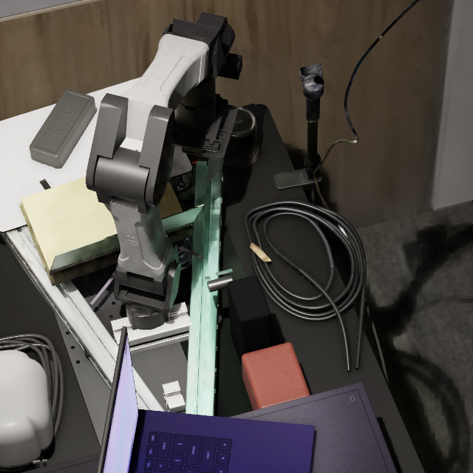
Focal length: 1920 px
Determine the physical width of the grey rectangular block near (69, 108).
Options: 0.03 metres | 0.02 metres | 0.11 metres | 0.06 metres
0.06 metres
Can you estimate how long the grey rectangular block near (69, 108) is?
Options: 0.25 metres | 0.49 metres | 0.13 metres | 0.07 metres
0.13 metres
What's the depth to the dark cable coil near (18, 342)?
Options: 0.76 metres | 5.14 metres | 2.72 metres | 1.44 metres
2.72 metres
